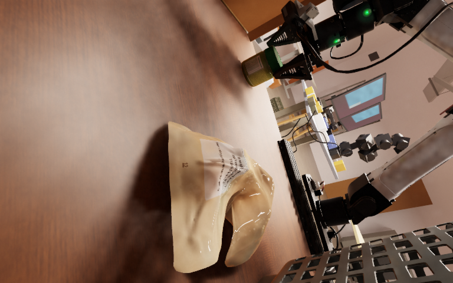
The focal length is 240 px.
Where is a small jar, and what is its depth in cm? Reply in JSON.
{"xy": [256, 67], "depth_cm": 53.6}
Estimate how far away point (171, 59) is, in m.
0.300
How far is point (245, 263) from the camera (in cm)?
29.3
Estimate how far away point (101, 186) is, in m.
0.164
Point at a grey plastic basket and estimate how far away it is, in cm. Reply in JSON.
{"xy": [372, 269], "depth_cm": 20.0}
